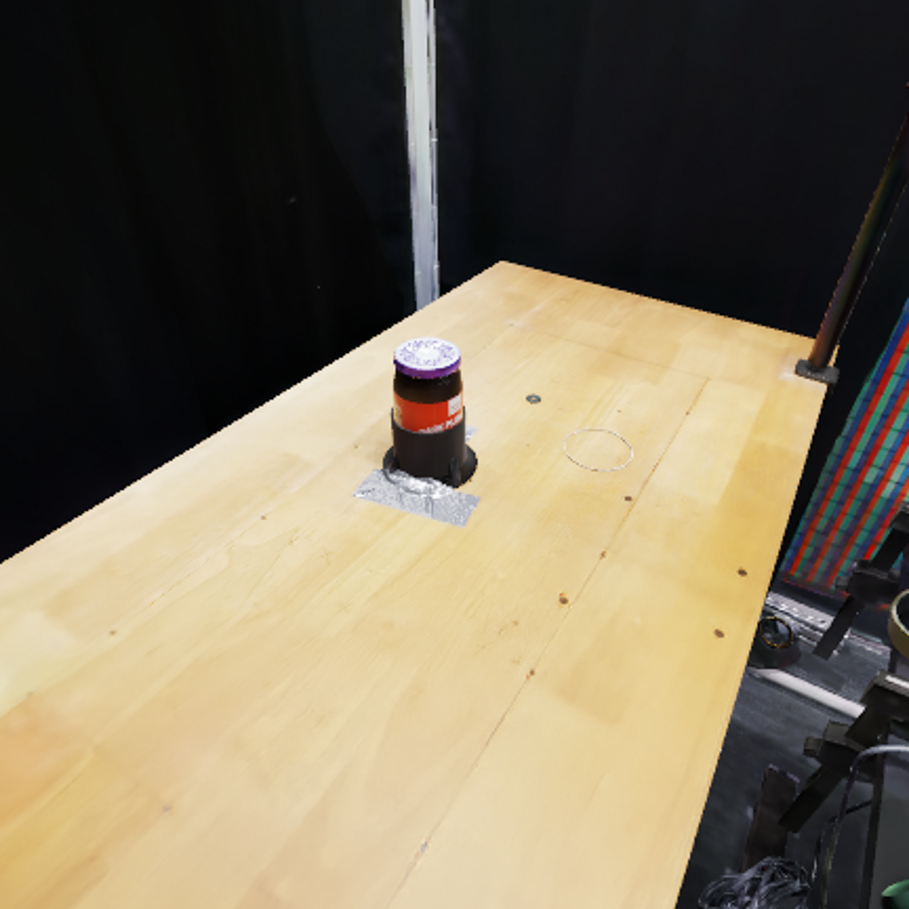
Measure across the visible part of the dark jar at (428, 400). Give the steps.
True span: about 6.8 cm
Opposite edges: (394, 400), (462, 400)
Span in the image = 462 - 394 = 68 px
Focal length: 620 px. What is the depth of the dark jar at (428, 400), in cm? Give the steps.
Distance = focal length * true span / span in the image = 620 * 6.8 / 68 = 62.0 cm
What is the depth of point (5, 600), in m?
0.52
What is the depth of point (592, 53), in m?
0.98
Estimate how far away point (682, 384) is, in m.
0.84
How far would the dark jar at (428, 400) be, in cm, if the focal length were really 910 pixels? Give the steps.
Distance = focal length * true span / span in the image = 910 * 6.8 / 68 = 91.0 cm
